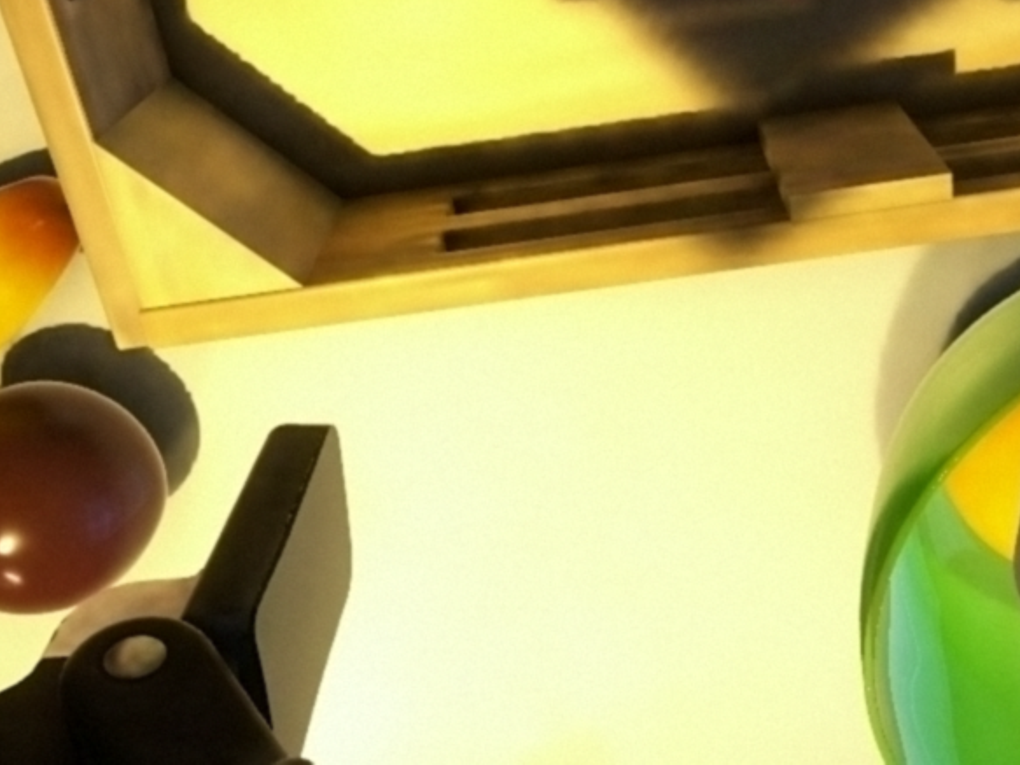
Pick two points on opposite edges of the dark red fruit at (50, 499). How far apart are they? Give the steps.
Real size: about 5.2 cm
Opposite edges: (50, 382), (50, 612)
Apparent size = 612 - 382 = 230 px
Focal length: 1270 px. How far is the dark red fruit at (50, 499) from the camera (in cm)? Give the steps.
Depth = focal length * real size / apparent size = 1270 * 5.2 / 230 = 28.7 cm
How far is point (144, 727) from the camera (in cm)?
9.3
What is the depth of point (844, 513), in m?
0.33
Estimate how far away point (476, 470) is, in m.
0.33
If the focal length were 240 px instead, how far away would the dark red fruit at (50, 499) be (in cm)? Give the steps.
Depth = focal length * real size / apparent size = 240 * 5.2 / 230 = 5.4 cm
